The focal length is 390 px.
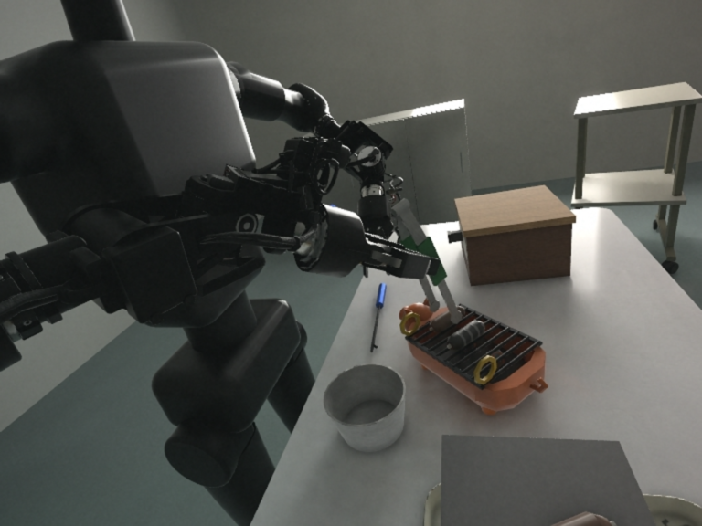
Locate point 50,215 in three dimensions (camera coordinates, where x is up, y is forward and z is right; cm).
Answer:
(5.9, 47.9, -37.1)

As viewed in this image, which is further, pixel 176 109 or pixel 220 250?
pixel 176 109

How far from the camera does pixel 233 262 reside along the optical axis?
0.386 metres

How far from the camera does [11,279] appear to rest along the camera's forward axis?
0.232 meters

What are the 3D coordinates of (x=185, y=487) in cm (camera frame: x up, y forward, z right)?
(-80.9, 139.7, -59.8)

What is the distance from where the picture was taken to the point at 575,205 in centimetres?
199.5

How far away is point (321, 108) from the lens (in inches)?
36.36

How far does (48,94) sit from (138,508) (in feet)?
4.861

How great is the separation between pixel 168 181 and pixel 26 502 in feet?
5.757

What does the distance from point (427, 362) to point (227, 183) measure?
1.290ft

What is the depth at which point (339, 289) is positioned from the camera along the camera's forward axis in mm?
2469

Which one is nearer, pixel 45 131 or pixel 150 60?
pixel 45 131

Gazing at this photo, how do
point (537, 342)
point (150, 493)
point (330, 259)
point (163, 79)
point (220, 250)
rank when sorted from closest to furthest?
point (220, 250) < point (330, 259) < point (163, 79) < point (537, 342) < point (150, 493)

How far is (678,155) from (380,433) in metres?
2.044

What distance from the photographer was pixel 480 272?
790 millimetres

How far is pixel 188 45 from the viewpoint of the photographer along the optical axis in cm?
55.8

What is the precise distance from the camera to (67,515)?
1.396 m
